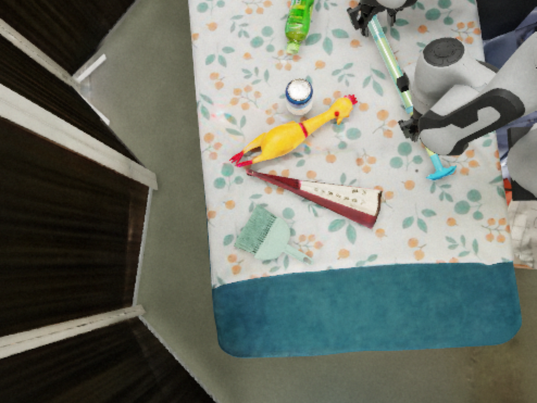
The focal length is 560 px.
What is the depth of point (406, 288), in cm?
133.3
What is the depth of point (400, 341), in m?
1.323
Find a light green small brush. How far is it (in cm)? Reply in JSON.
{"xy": [279, 236], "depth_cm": 139.5}
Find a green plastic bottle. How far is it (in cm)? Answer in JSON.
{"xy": [300, 10], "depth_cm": 139.3}
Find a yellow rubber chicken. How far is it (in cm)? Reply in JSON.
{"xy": [281, 137], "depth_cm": 135.9}
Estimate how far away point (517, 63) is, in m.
0.828
